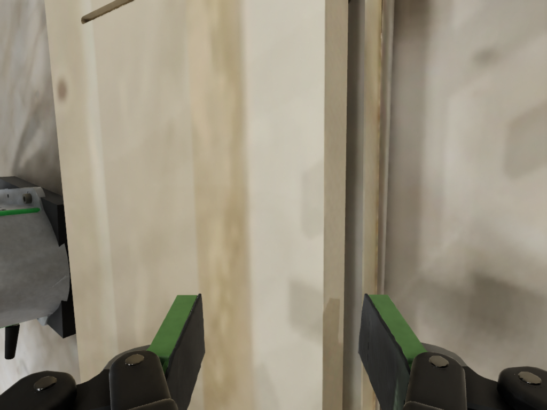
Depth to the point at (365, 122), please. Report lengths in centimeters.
Around 17.4cm
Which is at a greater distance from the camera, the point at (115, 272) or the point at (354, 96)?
The point at (115, 272)
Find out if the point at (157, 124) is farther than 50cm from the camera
No
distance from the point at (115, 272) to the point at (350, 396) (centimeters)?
Around 17.5cm
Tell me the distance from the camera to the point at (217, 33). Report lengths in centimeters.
Around 17.6cm
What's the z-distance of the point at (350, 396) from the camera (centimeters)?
Around 19.7cm
